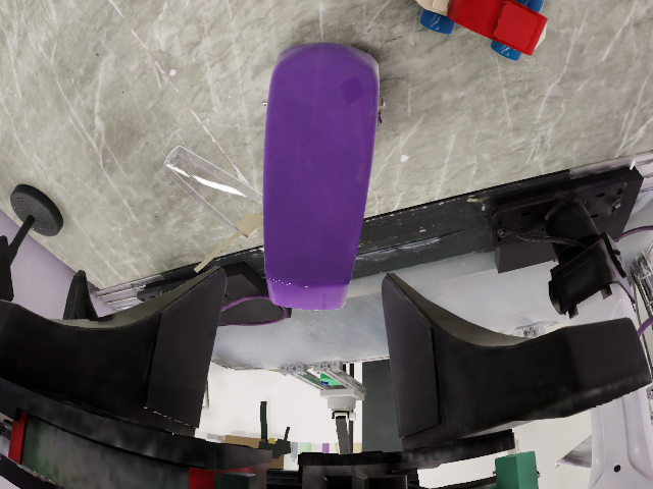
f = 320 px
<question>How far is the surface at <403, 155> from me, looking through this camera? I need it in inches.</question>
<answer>Roughly 12.5 inches.</answer>
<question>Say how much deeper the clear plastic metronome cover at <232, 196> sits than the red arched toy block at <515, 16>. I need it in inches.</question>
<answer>by 8.3 inches</answer>
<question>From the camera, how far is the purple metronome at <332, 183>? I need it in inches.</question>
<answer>Looks like 6.4 inches.</answer>
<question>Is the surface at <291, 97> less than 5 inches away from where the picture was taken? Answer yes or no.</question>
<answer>No.</answer>
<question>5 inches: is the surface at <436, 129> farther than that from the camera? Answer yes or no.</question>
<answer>Yes.</answer>
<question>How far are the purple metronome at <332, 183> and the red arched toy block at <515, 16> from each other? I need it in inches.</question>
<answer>My estimate is 6.3 inches.</answer>
